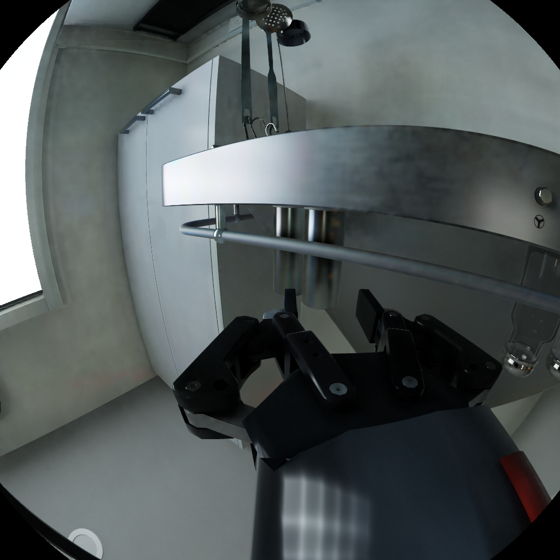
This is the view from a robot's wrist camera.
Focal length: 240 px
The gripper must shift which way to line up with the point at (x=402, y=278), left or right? Right.
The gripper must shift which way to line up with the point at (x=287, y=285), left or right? Left.
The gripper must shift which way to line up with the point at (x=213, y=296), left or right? Left.
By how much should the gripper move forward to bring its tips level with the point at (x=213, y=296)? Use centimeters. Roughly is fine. 29 centimeters.
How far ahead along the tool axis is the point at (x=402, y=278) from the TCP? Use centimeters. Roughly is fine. 6 centimeters.
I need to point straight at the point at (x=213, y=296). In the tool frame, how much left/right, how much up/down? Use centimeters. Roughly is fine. Left 18 centimeters; down 13 centimeters.
